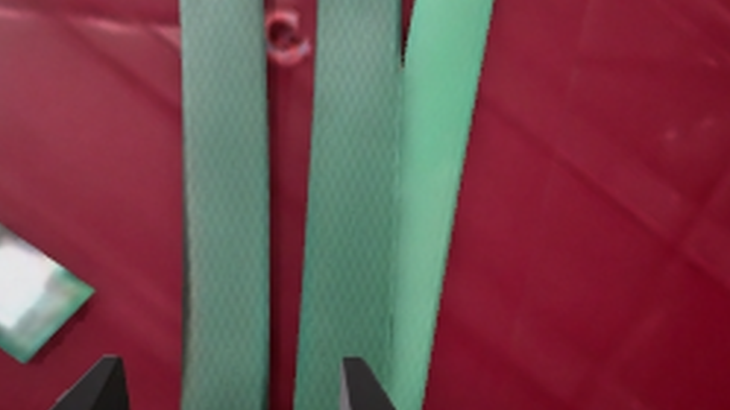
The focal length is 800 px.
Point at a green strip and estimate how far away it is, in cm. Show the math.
Location: (224, 19)
Edges: (182, 283), (269, 284)
Span in pixels = sqrt((269 - 182)^2 + (284 - 283)^2) = 87 px
Real span ≈ 1.6 cm
Distance = focal length * real span / span in pixels = 800 * 1.6 / 87 = 14.7 cm
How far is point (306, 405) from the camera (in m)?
0.146
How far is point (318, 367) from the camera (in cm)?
14.7
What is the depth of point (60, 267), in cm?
14.4
